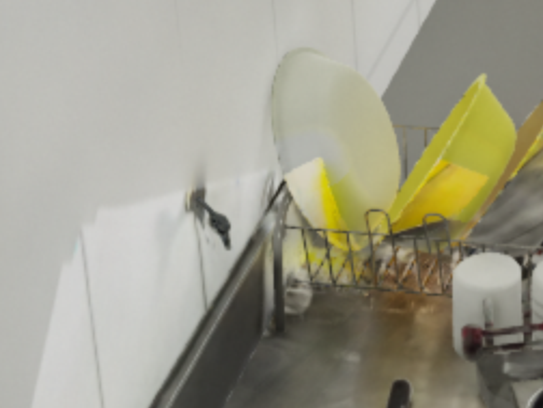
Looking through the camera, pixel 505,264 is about 3.38 meters away.
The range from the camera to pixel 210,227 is 3.29 meters.
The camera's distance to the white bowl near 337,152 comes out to 3.47 meters.
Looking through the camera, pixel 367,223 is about 3.42 meters away.
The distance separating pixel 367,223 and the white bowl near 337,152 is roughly 0.11 meters.
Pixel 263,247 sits 3.46 meters from the camera.
